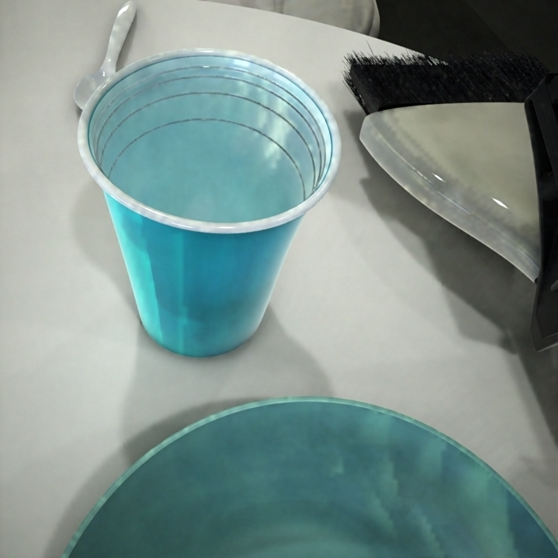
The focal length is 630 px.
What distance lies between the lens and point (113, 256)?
332 millimetres

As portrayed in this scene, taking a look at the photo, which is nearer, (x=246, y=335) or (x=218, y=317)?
(x=218, y=317)

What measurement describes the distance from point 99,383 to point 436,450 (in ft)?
0.506

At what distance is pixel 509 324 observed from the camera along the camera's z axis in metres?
0.341

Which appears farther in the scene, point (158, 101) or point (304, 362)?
point (304, 362)

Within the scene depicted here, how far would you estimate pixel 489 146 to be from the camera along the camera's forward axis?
13.67 inches

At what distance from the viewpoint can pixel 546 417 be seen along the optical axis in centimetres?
31.1

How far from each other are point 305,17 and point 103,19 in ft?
1.620

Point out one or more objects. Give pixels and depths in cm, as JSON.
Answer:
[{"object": "brush", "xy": [460, 163], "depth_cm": 33.5}, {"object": "white plastic spoon", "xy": [82, 97], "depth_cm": 39.2}, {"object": "blue plastic cup", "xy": [195, 169], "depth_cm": 29.3}]

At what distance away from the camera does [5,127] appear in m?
0.377

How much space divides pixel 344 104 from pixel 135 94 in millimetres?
217

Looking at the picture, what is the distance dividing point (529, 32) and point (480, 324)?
1.899m

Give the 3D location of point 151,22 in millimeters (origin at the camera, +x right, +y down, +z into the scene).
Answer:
(-93, -187, 457)

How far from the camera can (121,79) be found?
0.238 m

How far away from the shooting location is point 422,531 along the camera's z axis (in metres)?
0.248

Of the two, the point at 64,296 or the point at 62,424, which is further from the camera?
the point at 64,296

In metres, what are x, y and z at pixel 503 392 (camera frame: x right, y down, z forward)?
(0.113, 0.057, 0.316)

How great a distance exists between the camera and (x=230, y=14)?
1.564 ft
